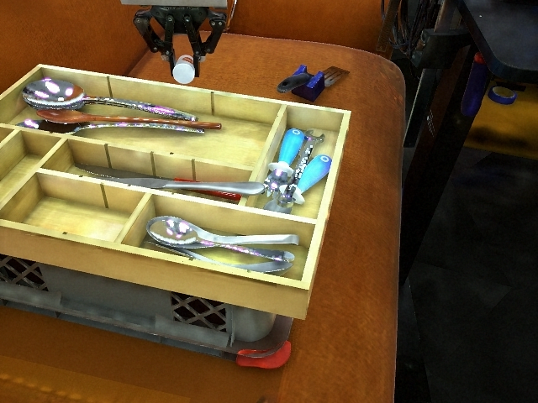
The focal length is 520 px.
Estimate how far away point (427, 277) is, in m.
1.259
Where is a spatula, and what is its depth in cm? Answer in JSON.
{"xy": [307, 81], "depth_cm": 93.7}
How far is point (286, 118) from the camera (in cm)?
68.6
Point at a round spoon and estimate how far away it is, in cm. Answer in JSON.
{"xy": [183, 233], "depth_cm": 53.3}
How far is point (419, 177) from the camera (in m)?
0.952
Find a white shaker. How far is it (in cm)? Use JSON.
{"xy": [181, 68], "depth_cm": 80.1}
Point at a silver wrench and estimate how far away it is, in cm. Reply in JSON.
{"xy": [308, 148], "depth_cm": 64.1}
